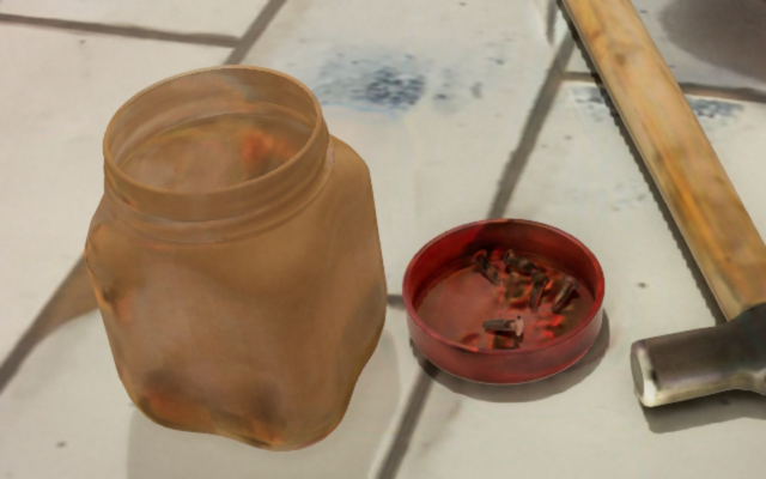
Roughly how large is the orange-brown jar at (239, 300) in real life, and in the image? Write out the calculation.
True size: about 11.1 cm
Edge pixels: (205, 67), (262, 448)
Apparent size = sqrt((262 - 205)^2 + (448 - 67)^2) = 385 px
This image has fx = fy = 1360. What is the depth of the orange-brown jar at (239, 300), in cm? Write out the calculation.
Depth = focal length * true size / apparent size = 1360 * 11.1 / 385 = 39.2 cm
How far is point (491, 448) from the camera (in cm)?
39.7
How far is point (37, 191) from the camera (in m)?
0.510
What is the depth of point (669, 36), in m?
0.555
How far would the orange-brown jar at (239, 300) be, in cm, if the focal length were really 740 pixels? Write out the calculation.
Depth = focal length * true size / apparent size = 740 * 11.1 / 385 = 21.3 cm
